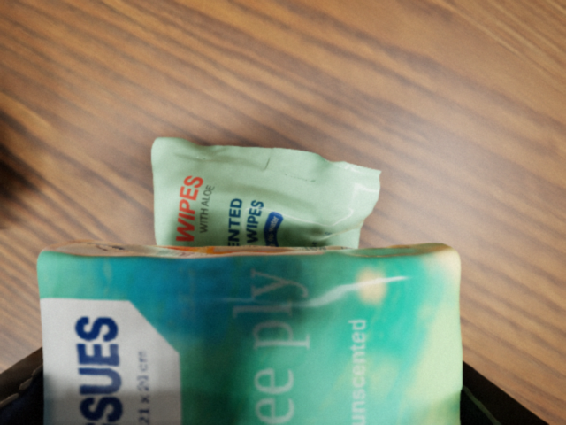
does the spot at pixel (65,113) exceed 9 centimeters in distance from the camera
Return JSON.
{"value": true}
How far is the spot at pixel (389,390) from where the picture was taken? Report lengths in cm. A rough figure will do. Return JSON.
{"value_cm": 7}
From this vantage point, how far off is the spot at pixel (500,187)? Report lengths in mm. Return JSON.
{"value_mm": 164}
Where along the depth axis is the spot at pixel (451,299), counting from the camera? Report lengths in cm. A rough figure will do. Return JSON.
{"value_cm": 7}
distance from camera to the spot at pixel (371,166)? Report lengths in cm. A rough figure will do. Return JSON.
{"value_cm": 16}
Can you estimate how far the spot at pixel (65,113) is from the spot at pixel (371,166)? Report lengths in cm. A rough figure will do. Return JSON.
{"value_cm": 11}
